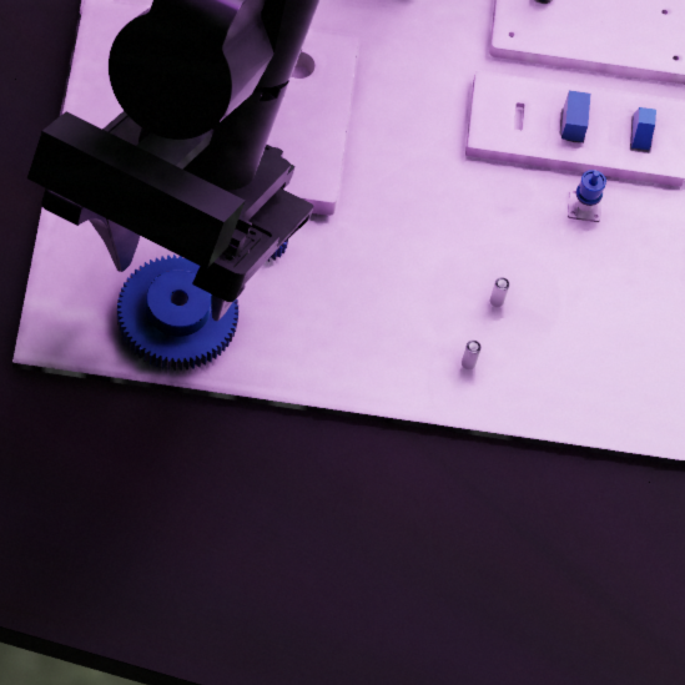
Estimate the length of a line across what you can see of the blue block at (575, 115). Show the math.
Physical size: about 2.6 cm
Edges: (573, 140), (578, 91)
Size in pixels = sqrt((578 - 573)^2 + (140 - 91)^2) = 49 px
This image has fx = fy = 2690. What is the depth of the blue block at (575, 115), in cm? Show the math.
Distance = focal length * physical size / size in pixels = 2690 * 2.6 / 49 = 142.7 cm
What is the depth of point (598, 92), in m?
1.451
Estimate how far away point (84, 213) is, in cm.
124.3
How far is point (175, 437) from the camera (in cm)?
136.2
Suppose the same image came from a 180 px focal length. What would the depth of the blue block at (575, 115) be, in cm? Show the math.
Distance = focal length * physical size / size in pixels = 180 * 2.6 / 49 = 9.6 cm
